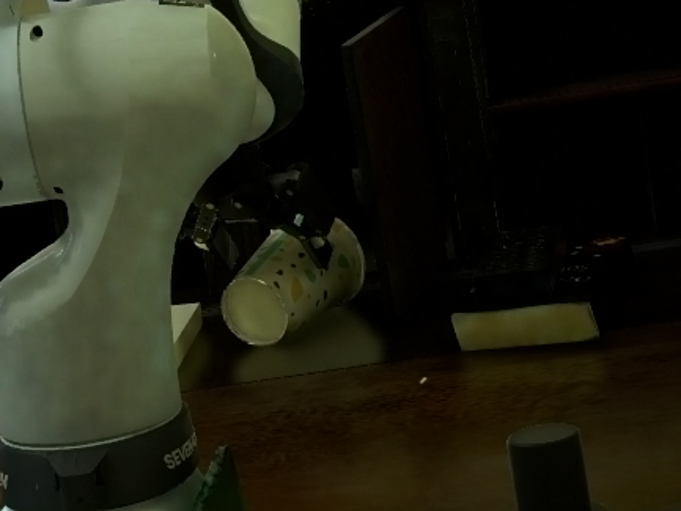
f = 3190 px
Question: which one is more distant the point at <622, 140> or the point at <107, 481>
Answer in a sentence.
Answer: The point at <622, 140> is further away.

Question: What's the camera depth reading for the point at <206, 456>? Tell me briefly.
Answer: Somewhere near 2.31 metres.

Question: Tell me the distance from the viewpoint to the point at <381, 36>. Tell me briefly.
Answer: 2.53 metres.

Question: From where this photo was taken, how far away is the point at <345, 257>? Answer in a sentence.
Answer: That's 2.56 metres.

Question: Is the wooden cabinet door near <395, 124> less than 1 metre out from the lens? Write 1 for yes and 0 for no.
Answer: 0

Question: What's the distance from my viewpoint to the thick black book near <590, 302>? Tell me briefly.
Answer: Depth: 2.38 metres.

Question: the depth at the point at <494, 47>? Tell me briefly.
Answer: 2.85 metres or so.

